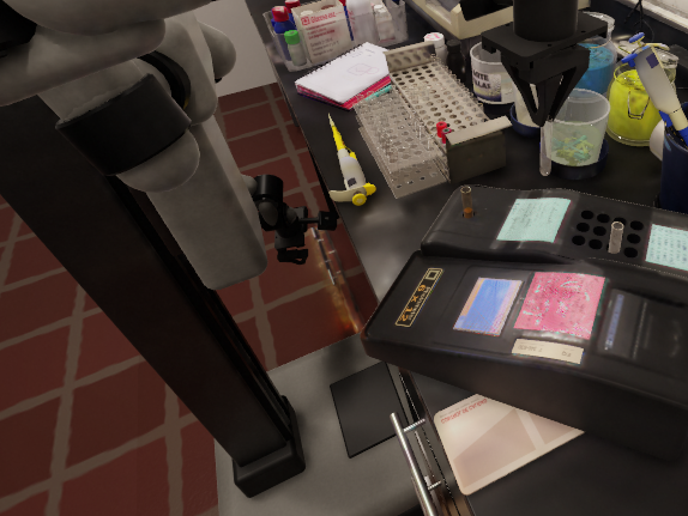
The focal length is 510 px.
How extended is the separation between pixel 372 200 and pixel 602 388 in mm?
454

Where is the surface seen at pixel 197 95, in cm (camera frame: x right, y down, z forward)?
(-15.1, -19.7, 63.0)

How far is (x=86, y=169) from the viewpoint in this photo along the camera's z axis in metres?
0.721

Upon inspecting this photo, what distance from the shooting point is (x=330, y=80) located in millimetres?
1018

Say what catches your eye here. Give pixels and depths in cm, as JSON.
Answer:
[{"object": "black analyser", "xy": [591, 341], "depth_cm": 41.7}]

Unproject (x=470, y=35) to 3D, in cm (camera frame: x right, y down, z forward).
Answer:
(25.6, -45.0, 92.2)

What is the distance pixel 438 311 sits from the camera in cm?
53.7

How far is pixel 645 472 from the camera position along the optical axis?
43.2cm

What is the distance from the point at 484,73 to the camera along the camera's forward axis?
80.1cm

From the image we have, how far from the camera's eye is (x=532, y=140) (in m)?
0.776

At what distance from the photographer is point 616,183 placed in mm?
663

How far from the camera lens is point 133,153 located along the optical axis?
0.549 m
